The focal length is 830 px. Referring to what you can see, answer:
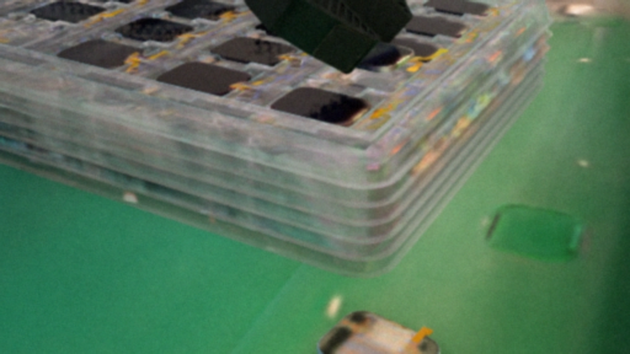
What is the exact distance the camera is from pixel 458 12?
21.51 inches

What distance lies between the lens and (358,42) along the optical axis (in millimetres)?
411

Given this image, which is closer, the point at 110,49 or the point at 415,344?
the point at 415,344

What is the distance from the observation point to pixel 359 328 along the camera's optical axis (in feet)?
1.150

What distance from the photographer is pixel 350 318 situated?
356 mm

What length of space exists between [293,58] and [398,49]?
2.39 inches

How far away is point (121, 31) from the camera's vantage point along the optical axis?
1.665 ft

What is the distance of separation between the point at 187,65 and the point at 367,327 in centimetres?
18.9

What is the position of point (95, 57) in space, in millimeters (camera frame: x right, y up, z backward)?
(-124, 68, -468)

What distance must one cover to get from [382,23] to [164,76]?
12.1 cm

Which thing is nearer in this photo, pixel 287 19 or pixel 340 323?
pixel 340 323

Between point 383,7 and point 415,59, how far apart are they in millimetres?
40

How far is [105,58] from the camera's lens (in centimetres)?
46.7

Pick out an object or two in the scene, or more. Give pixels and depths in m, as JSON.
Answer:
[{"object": "black watch screen", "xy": [385, 63], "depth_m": 0.427}]

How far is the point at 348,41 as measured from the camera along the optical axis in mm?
411

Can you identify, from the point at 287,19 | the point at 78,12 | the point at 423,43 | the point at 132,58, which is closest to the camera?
the point at 287,19

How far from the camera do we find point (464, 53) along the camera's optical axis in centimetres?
47.3

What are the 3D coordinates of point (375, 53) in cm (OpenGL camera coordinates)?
(3.2, 6.6, -44.0)
